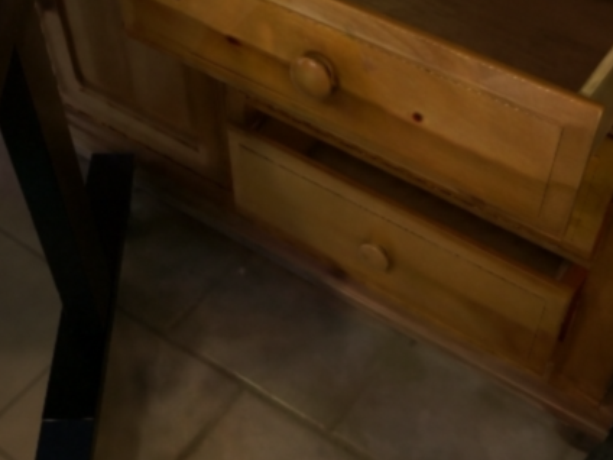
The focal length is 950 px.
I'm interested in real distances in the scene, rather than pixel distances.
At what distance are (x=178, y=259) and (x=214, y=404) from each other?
0.291 m

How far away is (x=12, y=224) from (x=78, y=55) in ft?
1.103

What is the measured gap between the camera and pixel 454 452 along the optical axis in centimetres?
139.2

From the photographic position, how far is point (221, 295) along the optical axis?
5.170ft

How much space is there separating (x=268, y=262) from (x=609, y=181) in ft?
2.348

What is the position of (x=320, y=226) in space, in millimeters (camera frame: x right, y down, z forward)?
(20, -5, 1367)

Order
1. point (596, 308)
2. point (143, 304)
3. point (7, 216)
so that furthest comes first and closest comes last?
1. point (7, 216)
2. point (143, 304)
3. point (596, 308)

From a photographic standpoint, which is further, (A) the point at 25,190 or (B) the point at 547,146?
(A) the point at 25,190

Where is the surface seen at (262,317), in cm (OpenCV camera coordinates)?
(-7.2, 14.3, 154.7)

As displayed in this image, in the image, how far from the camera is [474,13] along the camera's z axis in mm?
1056

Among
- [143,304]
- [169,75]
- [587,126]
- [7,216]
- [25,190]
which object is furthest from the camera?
[7,216]

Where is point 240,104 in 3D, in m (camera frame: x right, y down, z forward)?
(-0.095, -0.180, 1.367)

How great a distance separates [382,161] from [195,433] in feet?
1.658

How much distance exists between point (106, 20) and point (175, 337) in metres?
0.505

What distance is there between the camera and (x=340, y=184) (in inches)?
50.39

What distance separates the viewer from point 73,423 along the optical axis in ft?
4.208

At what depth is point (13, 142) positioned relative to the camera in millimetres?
1066

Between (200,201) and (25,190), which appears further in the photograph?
(200,201)

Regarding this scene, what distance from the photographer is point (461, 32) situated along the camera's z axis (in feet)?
3.393

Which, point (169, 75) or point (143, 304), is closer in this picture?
point (169, 75)

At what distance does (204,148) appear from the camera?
1499 millimetres

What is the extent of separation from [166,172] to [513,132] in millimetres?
915

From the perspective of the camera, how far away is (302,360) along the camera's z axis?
1.494 meters
